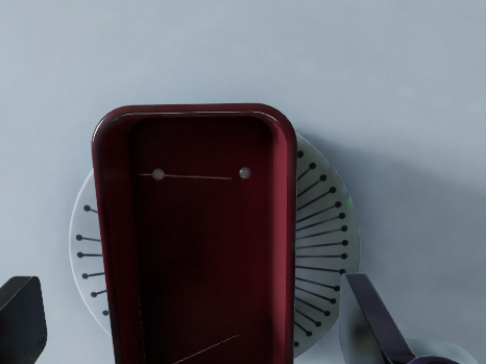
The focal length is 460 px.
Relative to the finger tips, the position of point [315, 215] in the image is higher.
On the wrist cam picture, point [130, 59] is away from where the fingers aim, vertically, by 6 centimetres up.
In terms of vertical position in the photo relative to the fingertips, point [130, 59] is further up.
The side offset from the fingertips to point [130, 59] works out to 3 centimetres to the left.
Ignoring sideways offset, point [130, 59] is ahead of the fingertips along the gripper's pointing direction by 6 centimetres.
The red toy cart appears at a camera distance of 14 centimetres.
